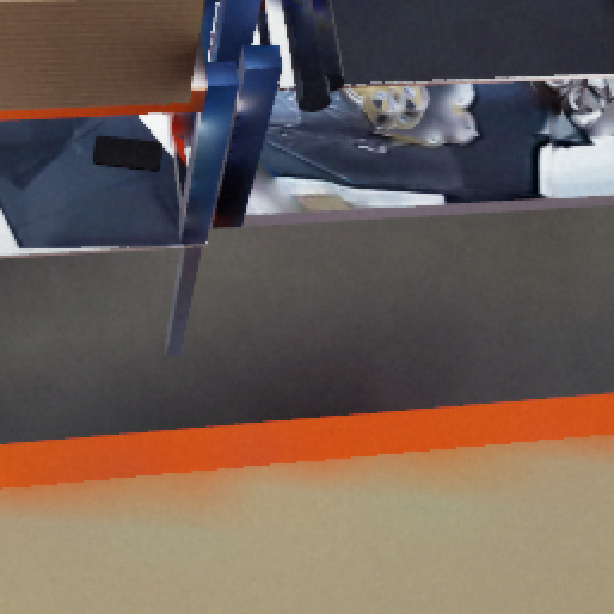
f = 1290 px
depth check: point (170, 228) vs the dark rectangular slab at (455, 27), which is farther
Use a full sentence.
Of point (170, 228) and the dark rectangular slab at (455, 27), the more distant from the viewpoint is point (170, 228).
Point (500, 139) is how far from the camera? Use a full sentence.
Measured from the camera, point (500, 139) is 3.25 metres away.
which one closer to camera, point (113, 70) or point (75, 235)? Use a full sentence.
The nearer to the camera, of point (113, 70) and point (75, 235), is point (113, 70).
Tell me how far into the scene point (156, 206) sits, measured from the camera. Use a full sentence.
The camera is separated from point (156, 206) by 3.02 metres.
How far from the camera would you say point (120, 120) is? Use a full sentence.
The distance between the lens and point (120, 120) is 3.10 metres.
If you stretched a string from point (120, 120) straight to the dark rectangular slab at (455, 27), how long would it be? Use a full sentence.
A straight line from point (120, 120) to the dark rectangular slab at (455, 27) would be 0.90 metres long.
